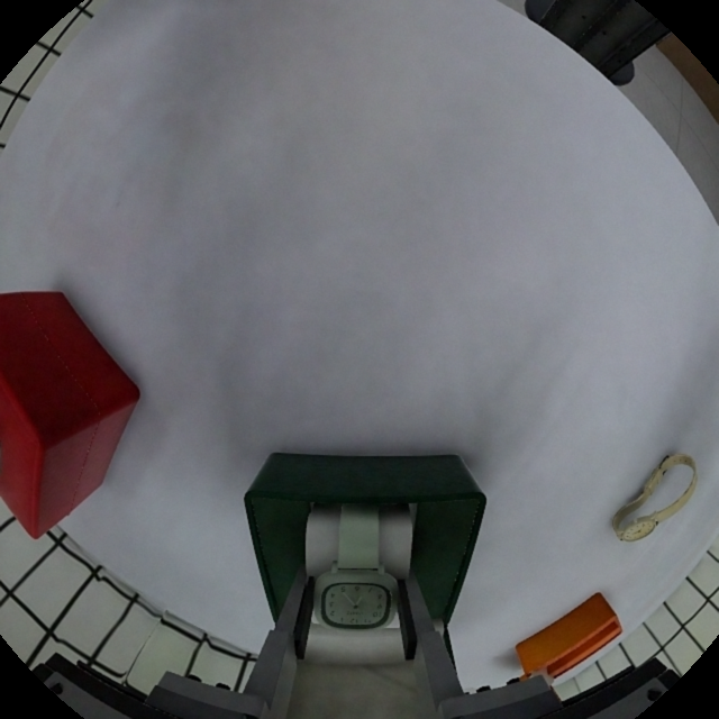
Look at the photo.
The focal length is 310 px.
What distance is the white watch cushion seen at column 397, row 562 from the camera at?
Looks like 10.6 centimeters.
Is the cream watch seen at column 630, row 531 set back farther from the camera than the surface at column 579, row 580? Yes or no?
No
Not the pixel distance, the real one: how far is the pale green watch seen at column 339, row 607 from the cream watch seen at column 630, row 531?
Roughly 21.8 centimeters.
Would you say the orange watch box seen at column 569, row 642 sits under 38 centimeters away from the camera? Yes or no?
Yes
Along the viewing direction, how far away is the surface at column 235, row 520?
16.5 centimeters, roughly.
